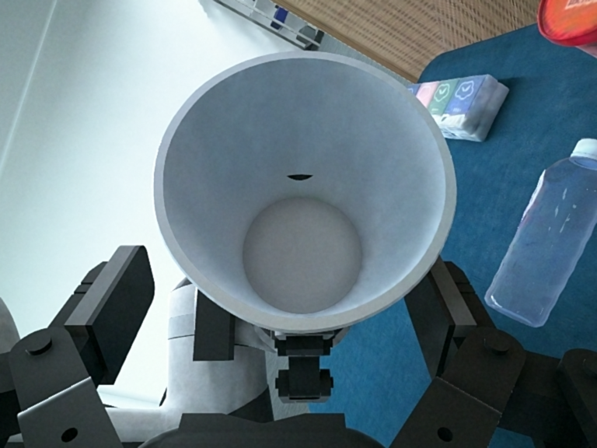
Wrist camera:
Input: Could you estimate how far the clear plastic bottle at (547, 271) is from the camera?
Output: Relative to the camera, the clear plastic bottle at (547, 271) sits at a depth of 355 mm.
Input: How far is the spot at pixel (417, 259) from me, looking through this camera?
Output: The distance between the lens and the spot at pixel (417, 259) is 92 mm.
Input: What's the extra depth of the spot at pixel (462, 157) beyond the spot at pixel (278, 229)?
Output: Along the optical axis, the spot at pixel (462, 157) is offset behind the spot at pixel (278, 229) by 407 mm.
Input: As seen in the photo, which lies farther from the camera: the white paper cup at (266, 105) or the spot at pixel (26, 440)?
Output: Seen from the camera, of the white paper cup at (266, 105) and the spot at pixel (26, 440) the further one is the white paper cup at (266, 105).
